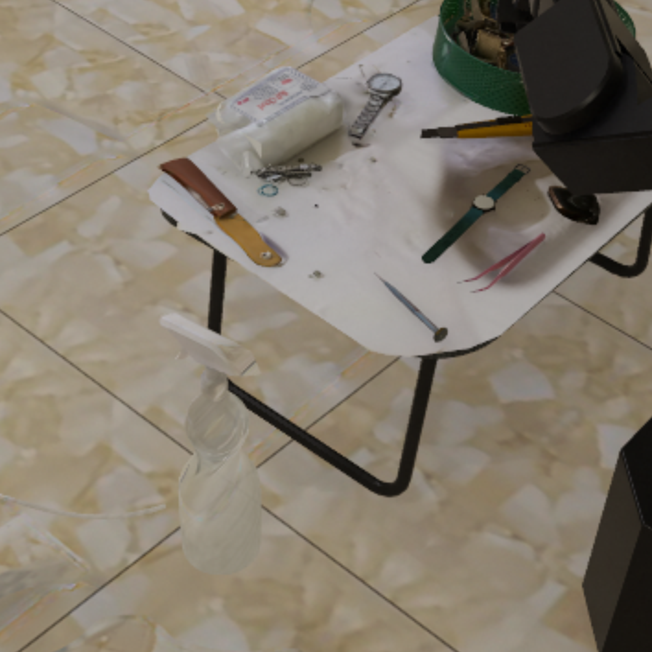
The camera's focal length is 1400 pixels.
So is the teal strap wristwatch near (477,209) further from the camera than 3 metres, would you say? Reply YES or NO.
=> NO
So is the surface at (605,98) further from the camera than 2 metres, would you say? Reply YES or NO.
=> NO
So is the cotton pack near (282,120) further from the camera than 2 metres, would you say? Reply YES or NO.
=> NO
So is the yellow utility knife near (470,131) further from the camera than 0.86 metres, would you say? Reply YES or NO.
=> YES
